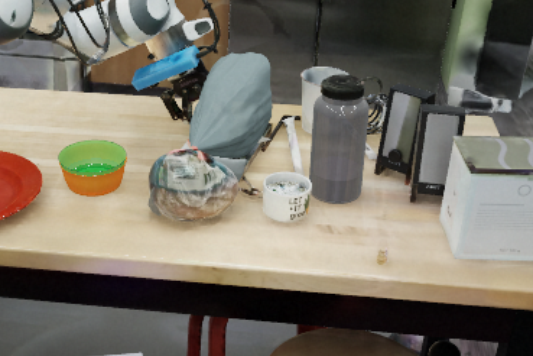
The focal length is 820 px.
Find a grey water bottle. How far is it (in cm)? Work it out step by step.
Pixel: (332, 149)
Endpoints: (310, 148), (365, 153)
Size in the image = sqrt((365 - 310)^2 + (153 - 148)^2) = 55 px
Actual size: about 9.1 cm
Distance = focal length * actual size / size in the image = 820 * 9.1 / 55 = 135.7 cm
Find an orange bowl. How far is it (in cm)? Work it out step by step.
Pixel: (77, 181)
Endpoints: (66, 183), (122, 174)
Size in the image = sqrt((122 - 66)^2 + (183 - 174)^2) = 57 px
Actual size: about 9.8 cm
Distance = focal length * actual size / size in the image = 820 * 9.8 / 57 = 141.0 cm
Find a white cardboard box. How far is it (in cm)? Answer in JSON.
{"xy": [468, 209], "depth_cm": 123.1}
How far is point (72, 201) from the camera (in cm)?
141.9
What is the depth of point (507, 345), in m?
1.29
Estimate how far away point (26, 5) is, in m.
1.08
